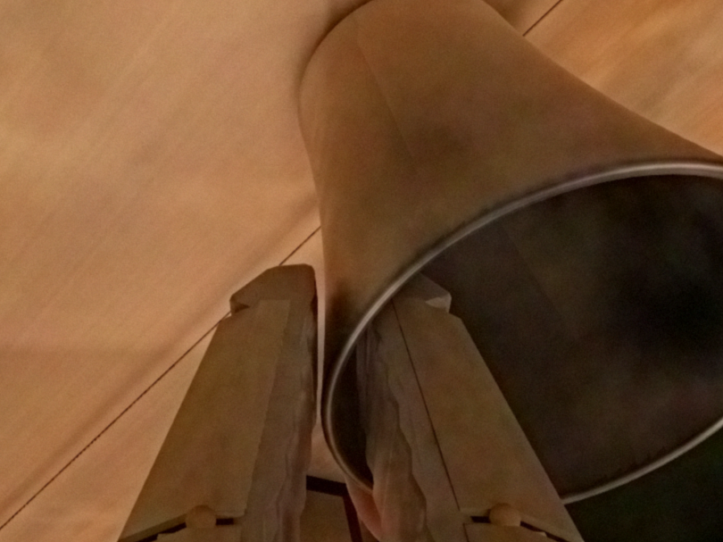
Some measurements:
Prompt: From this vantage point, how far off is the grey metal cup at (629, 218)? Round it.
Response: 6 in.

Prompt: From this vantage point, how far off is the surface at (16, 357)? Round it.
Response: 9 in.

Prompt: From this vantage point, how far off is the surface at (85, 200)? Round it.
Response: 7 in.

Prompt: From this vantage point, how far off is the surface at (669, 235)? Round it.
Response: 5 in.

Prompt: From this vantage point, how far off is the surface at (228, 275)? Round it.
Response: 9 in.

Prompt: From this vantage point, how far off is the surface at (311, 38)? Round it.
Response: 7 in.

